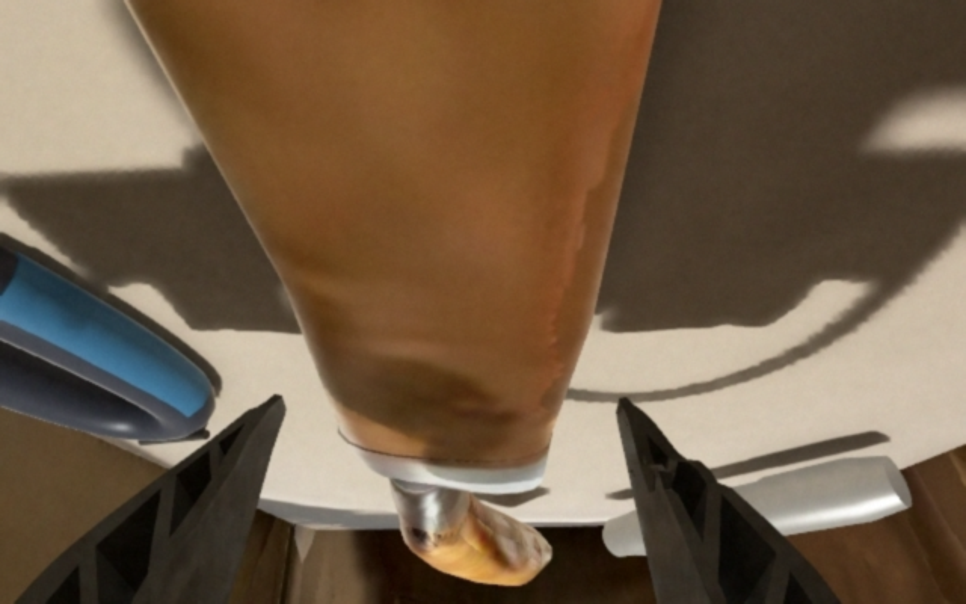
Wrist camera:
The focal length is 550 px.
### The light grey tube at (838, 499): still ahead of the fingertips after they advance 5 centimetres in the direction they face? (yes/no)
No

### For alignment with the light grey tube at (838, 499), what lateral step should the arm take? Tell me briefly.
About 12.1 centimetres right, I think.

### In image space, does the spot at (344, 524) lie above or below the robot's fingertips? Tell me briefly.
In the photo, the spot at (344, 524) is below the robot's fingertips.

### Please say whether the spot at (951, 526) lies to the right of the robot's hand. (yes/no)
Yes

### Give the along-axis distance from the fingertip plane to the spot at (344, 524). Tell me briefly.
About 9.5 centimetres.

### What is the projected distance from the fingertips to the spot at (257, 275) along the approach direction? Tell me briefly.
Approx. 0.9 centimetres.

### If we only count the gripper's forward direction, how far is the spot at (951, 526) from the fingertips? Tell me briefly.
3.2 centimetres from the fingertips.

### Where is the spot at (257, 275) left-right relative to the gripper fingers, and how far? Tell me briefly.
3.5 centimetres left.

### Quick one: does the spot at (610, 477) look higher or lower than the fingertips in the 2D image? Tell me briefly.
In the 2D image, the spot at (610, 477) appears lower than the fingertips.

